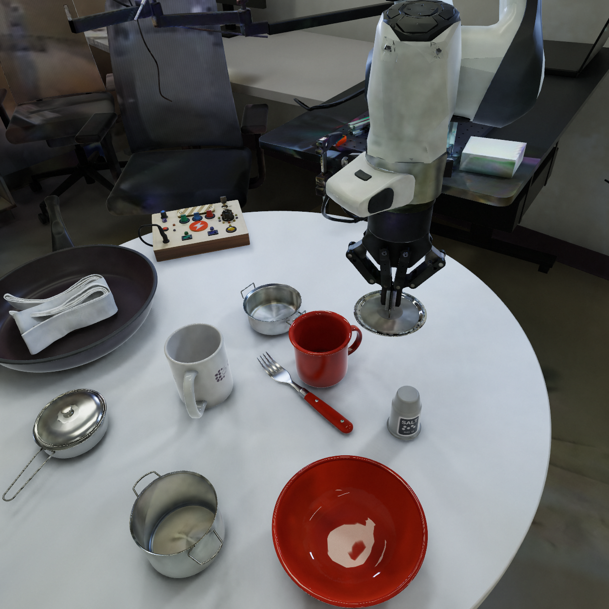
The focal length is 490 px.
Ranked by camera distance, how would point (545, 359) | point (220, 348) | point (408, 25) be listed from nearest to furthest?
1. point (408, 25)
2. point (220, 348)
3. point (545, 359)

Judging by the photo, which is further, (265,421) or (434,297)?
(434,297)

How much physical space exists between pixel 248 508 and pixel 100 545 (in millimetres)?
175

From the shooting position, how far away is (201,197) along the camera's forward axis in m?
1.697

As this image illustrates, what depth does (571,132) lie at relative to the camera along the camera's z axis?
184.0cm

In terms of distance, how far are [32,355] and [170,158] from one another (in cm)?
130.4

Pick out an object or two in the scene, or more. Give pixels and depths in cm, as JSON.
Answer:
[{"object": "white box", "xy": [506, 162], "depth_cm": 93.7}, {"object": "white mug", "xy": [212, 380], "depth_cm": 68.0}, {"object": "red bowl", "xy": [368, 553], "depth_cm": 54.3}, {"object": "fork", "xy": [327, 413], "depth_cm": 68.1}, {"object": "steel lid", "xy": [378, 319], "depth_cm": 66.4}, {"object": "tall steel pot", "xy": [159, 515], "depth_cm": 58.8}]

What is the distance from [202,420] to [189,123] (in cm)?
151.6

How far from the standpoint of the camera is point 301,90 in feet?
5.750

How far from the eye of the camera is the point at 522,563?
1.215 metres

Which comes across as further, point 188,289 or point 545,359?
point 545,359

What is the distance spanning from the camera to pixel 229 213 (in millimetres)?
1044

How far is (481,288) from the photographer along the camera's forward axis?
0.884 metres

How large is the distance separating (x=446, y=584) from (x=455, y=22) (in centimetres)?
55.6

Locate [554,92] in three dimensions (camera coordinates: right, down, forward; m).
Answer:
(0.675, -0.573, 1.319)

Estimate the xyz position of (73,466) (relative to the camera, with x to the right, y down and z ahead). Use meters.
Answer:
(-0.307, 0.217, 0.651)

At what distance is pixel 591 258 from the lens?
2.029m

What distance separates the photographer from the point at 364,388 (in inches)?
28.51
